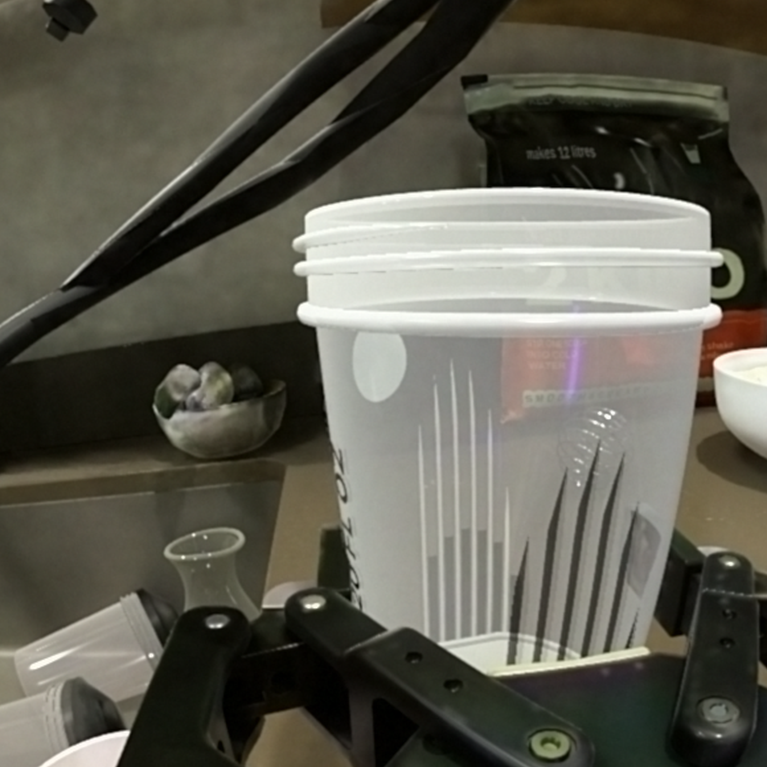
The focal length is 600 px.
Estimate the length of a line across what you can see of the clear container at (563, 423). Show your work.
Real size ≈ 7.0 cm
Edges: (332, 443), (692, 413)
Size in pixels = √((692 - 332)² + (443 - 413)²) = 361 px
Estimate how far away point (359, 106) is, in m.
0.067
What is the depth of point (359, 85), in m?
0.582
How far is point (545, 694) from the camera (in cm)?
8.5
